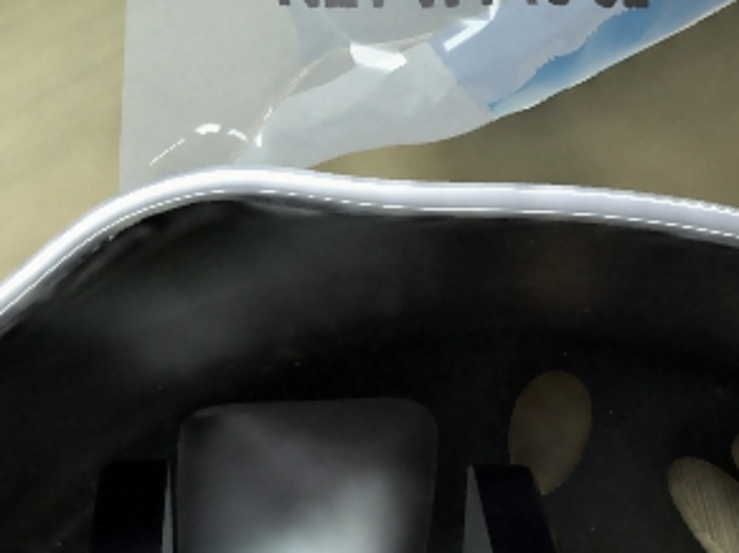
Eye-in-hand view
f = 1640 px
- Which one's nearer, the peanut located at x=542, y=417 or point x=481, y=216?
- That's point x=481, y=216.
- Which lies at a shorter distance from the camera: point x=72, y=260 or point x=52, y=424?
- Point x=72, y=260 sits closer.
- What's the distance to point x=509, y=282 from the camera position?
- It's about 6.3 in away.
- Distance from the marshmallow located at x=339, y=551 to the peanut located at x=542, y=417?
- Roughly 1.4 in.
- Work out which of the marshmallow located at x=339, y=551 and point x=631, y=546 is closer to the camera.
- The marshmallow located at x=339, y=551 is nearer the lens.
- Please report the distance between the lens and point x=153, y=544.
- It's 6.2 in away.
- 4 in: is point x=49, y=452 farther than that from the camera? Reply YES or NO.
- YES
